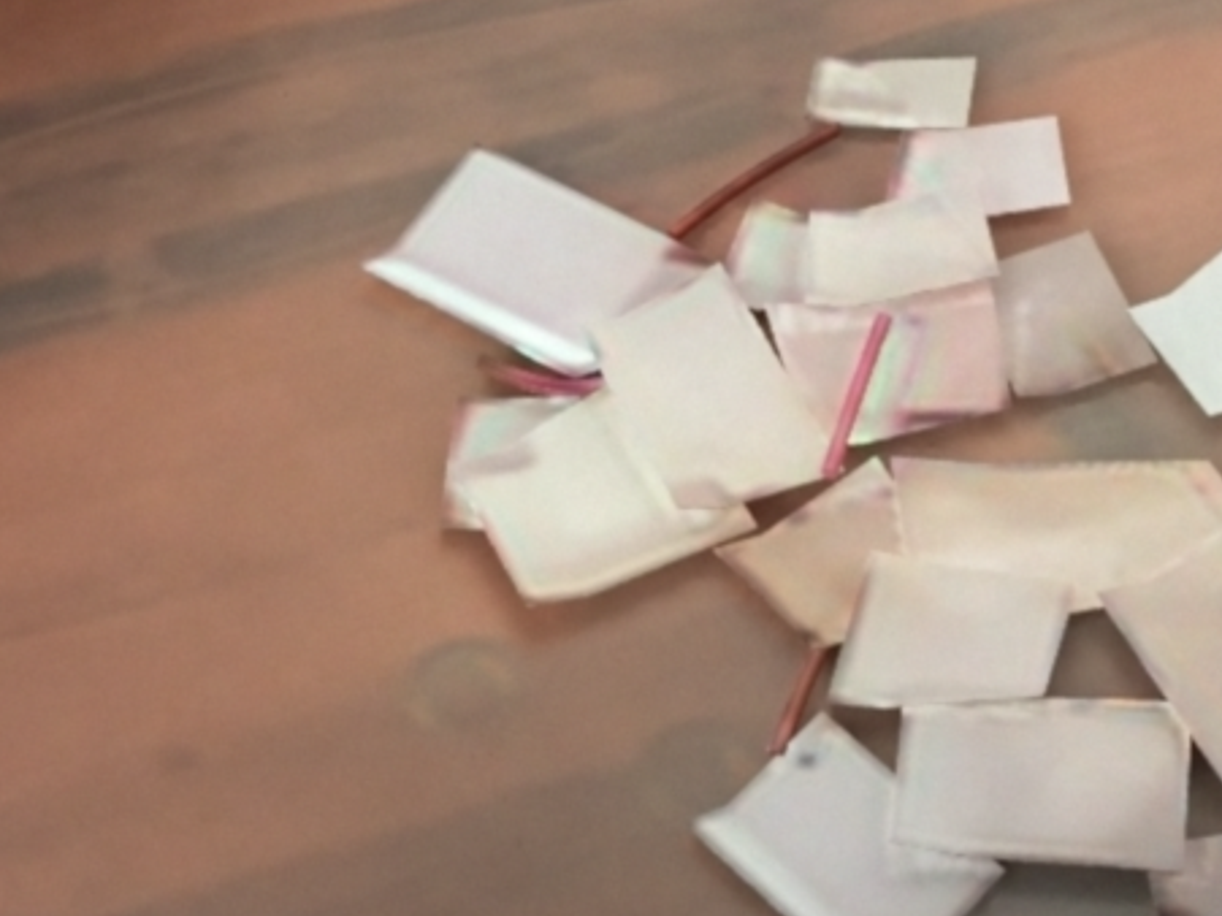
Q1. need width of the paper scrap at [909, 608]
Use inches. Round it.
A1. 1 inch.

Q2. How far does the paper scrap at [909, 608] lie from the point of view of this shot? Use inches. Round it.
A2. 13 inches.

